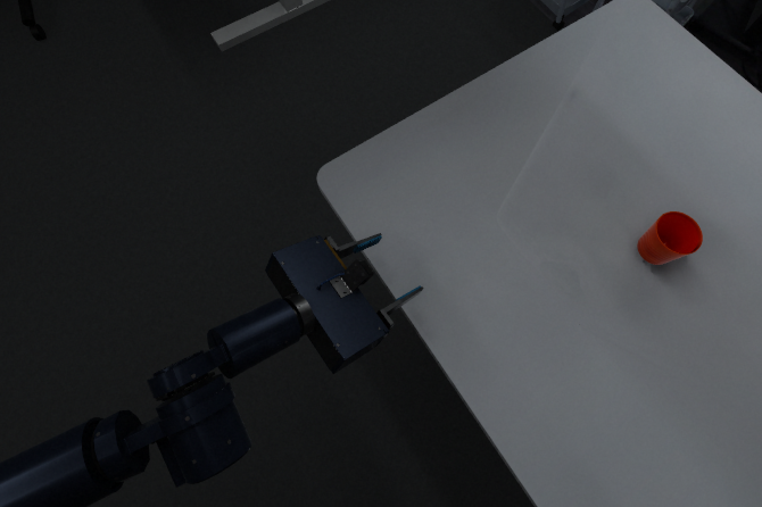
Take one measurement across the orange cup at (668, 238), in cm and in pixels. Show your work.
Real span ≈ 6.8 cm
Edges: (660, 216), (676, 259)
Span in the image = √((676 − 660)² + (259 − 216)²) = 46 px
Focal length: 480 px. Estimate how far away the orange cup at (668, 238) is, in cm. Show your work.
Depth = focal length × real span ÷ span in the image = 480 × 6.8 ÷ 46 = 71.0 cm
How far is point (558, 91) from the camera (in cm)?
90.3
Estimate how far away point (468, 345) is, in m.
0.71
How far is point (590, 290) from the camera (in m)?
0.75
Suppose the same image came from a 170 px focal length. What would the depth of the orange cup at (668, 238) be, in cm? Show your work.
Depth = focal length × real span ÷ span in the image = 170 × 6.8 ÷ 46 = 25.1 cm
